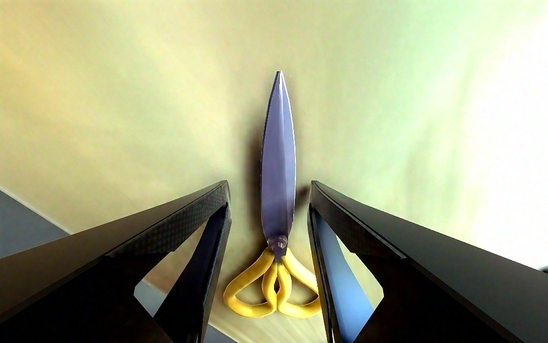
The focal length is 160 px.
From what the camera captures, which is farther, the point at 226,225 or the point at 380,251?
the point at 226,225

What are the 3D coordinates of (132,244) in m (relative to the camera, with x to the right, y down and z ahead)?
(-0.025, 0.013, 0.029)

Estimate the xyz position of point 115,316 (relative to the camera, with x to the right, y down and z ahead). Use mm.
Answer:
(-27, 25, 28)

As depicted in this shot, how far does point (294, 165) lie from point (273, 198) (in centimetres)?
2.0

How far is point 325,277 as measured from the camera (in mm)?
64

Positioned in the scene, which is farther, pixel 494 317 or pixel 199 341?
pixel 199 341

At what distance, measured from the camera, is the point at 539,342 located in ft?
0.05

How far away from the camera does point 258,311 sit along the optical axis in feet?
0.52

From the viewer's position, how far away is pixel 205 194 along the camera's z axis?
2.39 inches

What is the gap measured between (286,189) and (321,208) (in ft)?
0.07

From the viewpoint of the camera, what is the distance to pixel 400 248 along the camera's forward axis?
28mm

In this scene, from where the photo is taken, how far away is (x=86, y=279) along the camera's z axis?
0.02 meters

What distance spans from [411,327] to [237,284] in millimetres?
130

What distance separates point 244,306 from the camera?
16.0 cm

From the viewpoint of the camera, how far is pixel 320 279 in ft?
0.20

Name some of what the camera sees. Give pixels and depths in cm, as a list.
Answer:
- yellow handled scissors (279,124): 6.3 cm

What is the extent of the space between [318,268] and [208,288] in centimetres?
4.2

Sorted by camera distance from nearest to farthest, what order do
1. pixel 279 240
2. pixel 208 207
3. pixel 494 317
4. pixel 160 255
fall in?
pixel 494 317 → pixel 160 255 → pixel 208 207 → pixel 279 240
